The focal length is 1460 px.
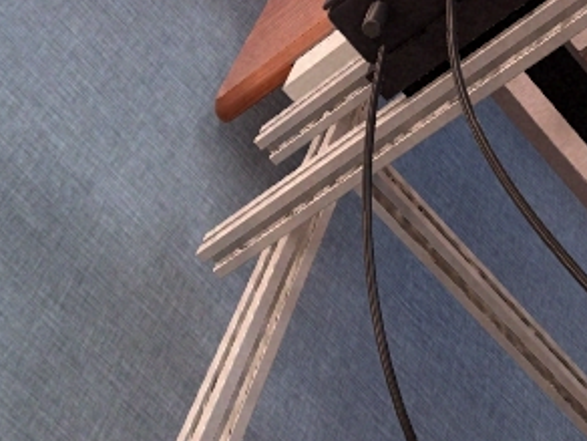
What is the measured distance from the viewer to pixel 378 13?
662mm

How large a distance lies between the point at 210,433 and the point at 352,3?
0.682ft

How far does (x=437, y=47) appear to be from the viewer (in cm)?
67.6

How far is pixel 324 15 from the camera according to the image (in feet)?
3.370

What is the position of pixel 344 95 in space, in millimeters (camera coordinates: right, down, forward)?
(30, -72, 845)

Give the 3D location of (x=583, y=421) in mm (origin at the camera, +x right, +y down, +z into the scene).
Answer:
(184, 128, 918)

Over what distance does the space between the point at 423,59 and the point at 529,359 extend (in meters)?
0.292

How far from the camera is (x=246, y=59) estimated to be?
1107 millimetres

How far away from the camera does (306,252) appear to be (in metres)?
0.755

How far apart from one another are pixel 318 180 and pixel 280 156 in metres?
0.144

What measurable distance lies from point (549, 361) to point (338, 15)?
31.6 cm

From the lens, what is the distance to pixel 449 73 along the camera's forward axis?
68.1 centimetres

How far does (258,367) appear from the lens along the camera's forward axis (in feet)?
2.220

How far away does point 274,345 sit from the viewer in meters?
0.694

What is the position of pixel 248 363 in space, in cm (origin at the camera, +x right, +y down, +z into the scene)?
(-2.1, 6.6, 68.3)

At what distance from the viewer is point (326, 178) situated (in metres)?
0.735
